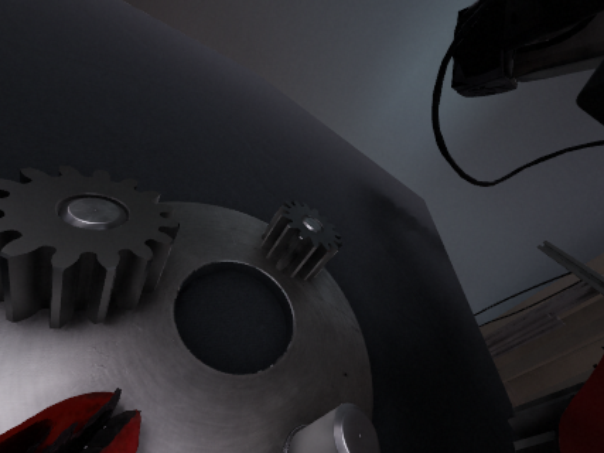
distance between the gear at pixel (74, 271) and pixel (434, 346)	8.1 inches
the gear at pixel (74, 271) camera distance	2.2 inches
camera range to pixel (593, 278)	25.9 inches
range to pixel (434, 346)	6.6 inches
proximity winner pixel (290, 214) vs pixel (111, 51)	pixel (290, 214)
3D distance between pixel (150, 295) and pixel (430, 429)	5.6 inches
